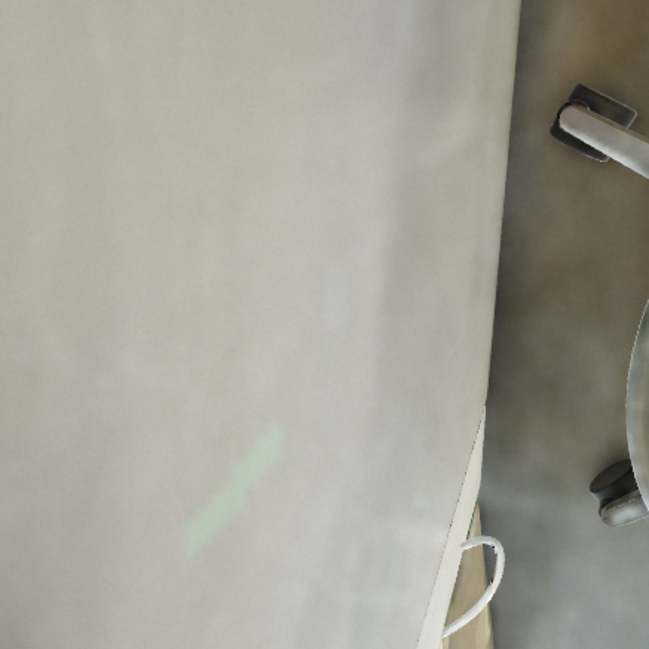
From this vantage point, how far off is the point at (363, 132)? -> 13.6 in
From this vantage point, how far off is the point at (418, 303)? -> 20.0 in
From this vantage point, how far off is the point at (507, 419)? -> 41.0 in
